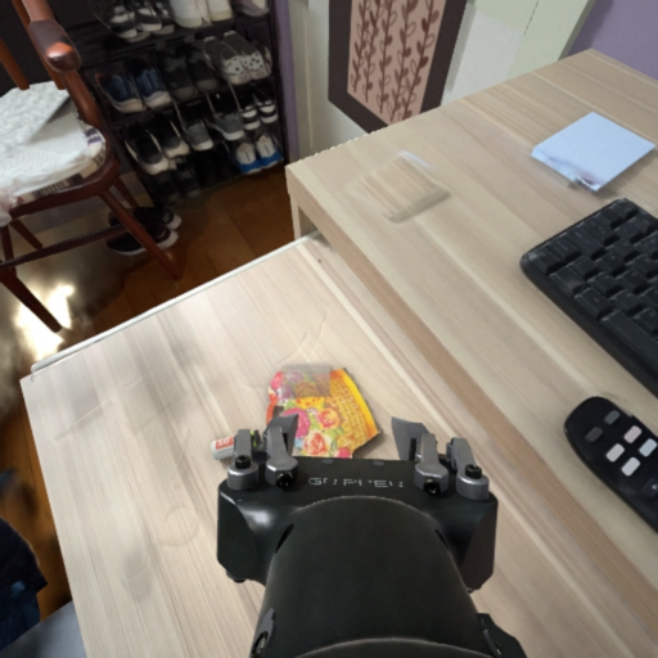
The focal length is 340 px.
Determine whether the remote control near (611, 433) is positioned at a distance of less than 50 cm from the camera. Yes
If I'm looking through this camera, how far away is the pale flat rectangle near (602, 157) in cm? 34.9 cm
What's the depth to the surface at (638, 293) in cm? 25.4 cm
